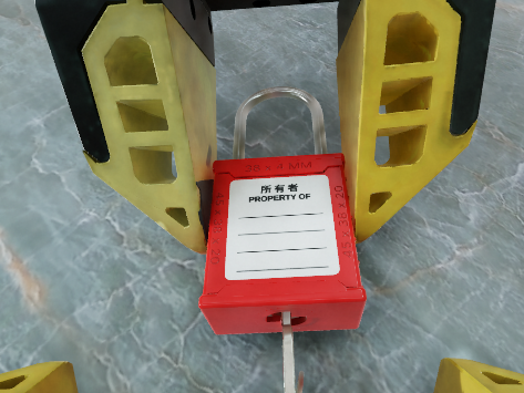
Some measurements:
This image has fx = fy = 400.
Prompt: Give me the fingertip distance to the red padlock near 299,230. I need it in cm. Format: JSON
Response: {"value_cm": 3.5}

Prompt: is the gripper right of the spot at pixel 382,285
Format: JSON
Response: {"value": false}

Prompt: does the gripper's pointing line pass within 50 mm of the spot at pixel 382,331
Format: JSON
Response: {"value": true}

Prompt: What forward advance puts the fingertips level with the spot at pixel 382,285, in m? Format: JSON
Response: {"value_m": 0.039}

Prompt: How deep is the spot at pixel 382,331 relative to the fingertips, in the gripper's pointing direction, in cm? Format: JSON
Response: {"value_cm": 2.6}

